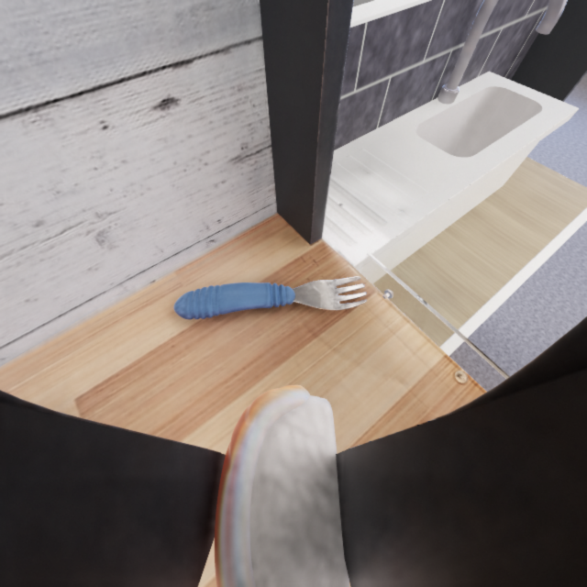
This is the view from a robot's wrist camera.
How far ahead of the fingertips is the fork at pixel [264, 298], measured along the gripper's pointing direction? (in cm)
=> Something like 10.6 cm.
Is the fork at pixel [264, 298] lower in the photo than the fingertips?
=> No.
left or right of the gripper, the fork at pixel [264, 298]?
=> That's left.
